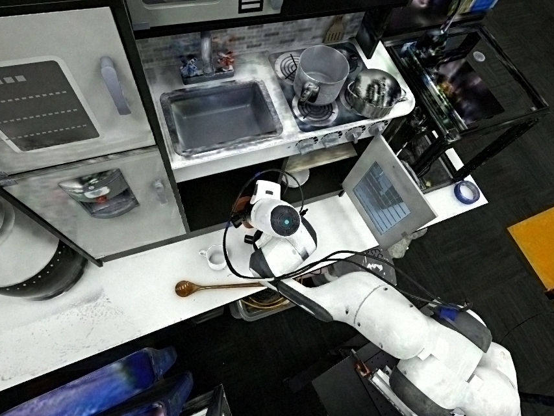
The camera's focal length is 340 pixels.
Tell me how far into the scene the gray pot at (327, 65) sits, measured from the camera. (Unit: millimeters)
869 mm
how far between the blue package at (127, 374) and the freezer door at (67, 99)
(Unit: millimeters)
712 mm
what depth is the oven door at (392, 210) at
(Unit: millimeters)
1060 mm
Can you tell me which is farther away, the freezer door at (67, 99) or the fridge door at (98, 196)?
The fridge door
